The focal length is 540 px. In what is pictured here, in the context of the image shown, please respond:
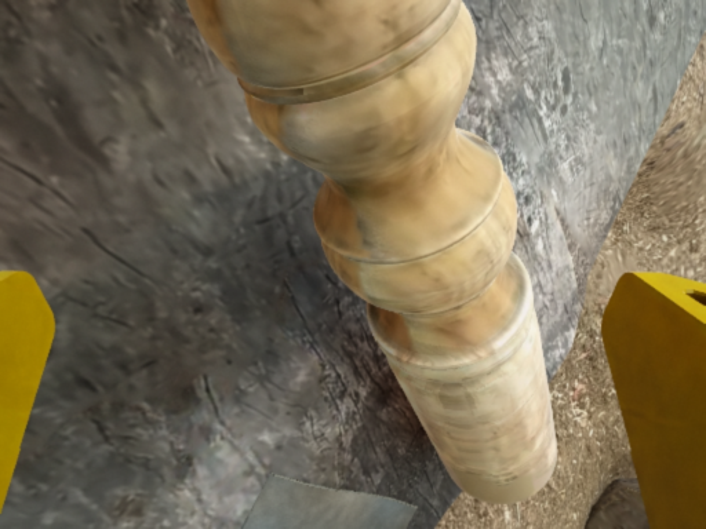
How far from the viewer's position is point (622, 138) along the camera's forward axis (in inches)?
18.61

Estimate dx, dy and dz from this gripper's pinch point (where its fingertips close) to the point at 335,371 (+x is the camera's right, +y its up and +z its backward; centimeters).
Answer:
(-0.5, -5.8, -23.2)

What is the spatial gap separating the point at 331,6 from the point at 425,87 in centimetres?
3.5

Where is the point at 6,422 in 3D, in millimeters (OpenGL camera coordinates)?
(-53, -24, -83)

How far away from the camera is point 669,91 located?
0.508 meters

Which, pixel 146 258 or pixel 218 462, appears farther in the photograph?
pixel 218 462

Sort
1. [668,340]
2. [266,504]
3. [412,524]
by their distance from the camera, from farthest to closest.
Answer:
[412,524] > [266,504] > [668,340]

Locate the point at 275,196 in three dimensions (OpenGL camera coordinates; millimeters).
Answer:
(-39, 34, -270)

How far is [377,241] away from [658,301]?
0.119 metres

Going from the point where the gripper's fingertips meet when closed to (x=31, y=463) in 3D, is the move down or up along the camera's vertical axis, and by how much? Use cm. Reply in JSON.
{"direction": "down", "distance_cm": 7.8}

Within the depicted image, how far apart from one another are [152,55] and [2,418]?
177 mm

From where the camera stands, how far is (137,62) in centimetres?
21.6

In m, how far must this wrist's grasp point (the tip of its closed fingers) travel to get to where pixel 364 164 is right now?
0.082

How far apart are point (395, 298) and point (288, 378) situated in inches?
4.84

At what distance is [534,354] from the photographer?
10.19 inches

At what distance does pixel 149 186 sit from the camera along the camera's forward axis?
0.230 meters

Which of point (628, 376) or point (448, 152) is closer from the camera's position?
point (628, 376)

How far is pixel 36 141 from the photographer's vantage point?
201 mm

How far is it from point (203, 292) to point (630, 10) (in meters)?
0.406

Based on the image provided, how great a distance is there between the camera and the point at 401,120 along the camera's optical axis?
0.149m

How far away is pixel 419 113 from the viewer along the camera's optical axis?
150 millimetres

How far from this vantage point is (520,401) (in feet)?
0.879

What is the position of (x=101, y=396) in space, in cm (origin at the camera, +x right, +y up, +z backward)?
(-11.0, -5.8, -23.8)

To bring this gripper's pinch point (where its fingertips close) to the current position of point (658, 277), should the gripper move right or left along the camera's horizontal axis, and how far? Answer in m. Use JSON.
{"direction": "right", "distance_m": 0.051}

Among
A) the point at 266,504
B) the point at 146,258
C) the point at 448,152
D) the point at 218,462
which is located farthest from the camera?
the point at 266,504

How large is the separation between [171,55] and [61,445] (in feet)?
0.563

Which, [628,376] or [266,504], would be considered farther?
[266,504]
